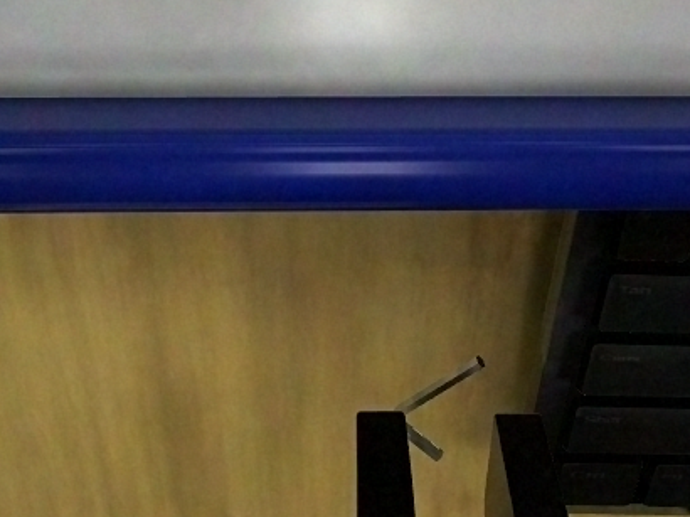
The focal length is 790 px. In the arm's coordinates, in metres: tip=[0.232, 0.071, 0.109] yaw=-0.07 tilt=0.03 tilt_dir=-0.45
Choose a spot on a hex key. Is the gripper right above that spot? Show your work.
Hex key: pixel (472, 369)
Going straight down, the gripper lands at: (405, 206)
Error right in the image: about 0.005 m
Error up in the image: about 0.012 m (measured in the arm's xy plane; from this camera angle, the point appears below the landing spot)
Image right, in the arm's axes = (cos(yaw), sin(yaw)) = (cos(-0.07), sin(-0.07)) = (0.998, -0.070)
Image up, in the arm's axes = (-sin(yaw), cos(yaw)) = (0.070, 0.998)
Move = error right * image right + error up * image up = 0.005 * (0.998, -0.070) + 0.012 * (0.070, 0.998) = (0.006, 0.012) m
Target = tip + move = (0.232, 0.071) + (0.006, 0.012) = (0.238, 0.083) m
Distance to move = sqrt(0.006^2 + 0.012^2) = 0.013 m
Lined up (within 0.02 m)? 0.013 < 0.02, so yes
